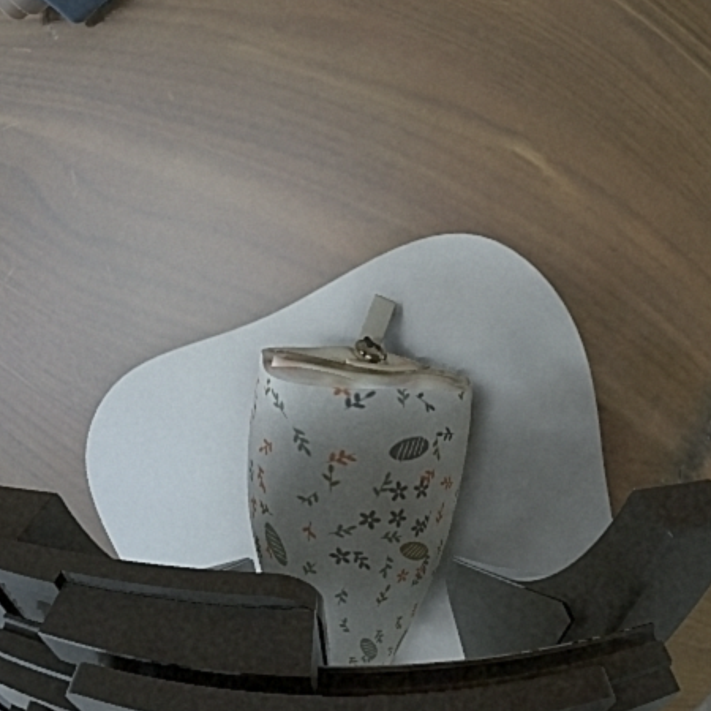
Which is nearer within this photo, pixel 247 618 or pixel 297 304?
pixel 247 618

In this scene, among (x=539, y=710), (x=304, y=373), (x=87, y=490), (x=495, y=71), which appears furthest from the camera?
(x=87, y=490)

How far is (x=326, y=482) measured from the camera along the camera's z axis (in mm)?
107

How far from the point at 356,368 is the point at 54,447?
0.150 meters

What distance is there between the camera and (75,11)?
11.7 centimetres

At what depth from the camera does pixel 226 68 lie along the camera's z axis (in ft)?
0.445

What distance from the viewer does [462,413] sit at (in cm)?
13.1

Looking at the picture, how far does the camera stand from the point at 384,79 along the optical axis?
0.445 feet

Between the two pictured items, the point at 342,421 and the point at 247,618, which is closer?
the point at 247,618

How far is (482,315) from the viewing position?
0.471 ft

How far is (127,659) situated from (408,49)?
183mm

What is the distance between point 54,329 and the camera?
5.98 inches

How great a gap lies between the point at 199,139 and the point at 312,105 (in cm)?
4.3

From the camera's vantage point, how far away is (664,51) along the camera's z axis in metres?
0.126

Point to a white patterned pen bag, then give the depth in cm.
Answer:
(391,421), 11.4 cm

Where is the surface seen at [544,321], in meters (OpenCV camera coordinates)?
(0.067, -0.013, 0.143)

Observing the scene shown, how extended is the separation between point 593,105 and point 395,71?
0.079m

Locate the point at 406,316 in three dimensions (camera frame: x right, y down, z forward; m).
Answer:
(0.017, -0.013, 0.144)
